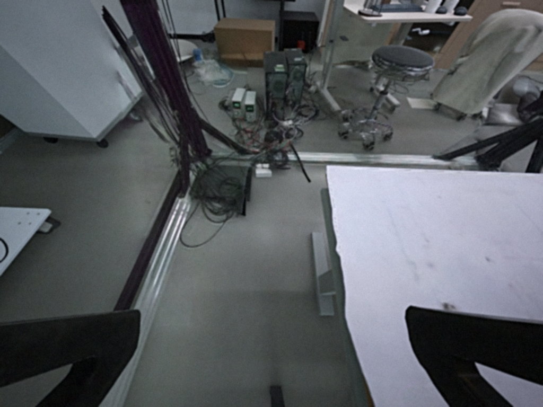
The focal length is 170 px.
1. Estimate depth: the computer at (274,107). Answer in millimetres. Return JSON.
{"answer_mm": 1438}
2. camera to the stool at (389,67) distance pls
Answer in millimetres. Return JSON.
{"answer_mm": 965}
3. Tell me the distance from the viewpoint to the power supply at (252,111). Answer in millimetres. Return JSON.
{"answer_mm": 1448}
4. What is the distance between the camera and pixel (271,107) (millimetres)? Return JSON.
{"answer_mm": 1436}
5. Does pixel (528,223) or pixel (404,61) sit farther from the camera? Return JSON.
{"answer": "pixel (404,61)"}
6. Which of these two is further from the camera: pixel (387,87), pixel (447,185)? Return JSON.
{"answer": "pixel (387,87)"}
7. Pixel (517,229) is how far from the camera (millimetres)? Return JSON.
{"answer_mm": 384}
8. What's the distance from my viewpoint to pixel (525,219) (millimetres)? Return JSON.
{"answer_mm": 398}
